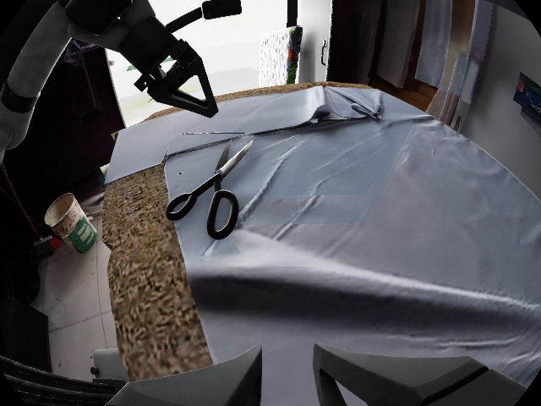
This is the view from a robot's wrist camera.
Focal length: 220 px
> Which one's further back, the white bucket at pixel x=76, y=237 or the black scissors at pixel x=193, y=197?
The white bucket.
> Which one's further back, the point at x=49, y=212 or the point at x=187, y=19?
The point at x=49, y=212.
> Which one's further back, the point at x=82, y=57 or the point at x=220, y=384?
The point at x=82, y=57.
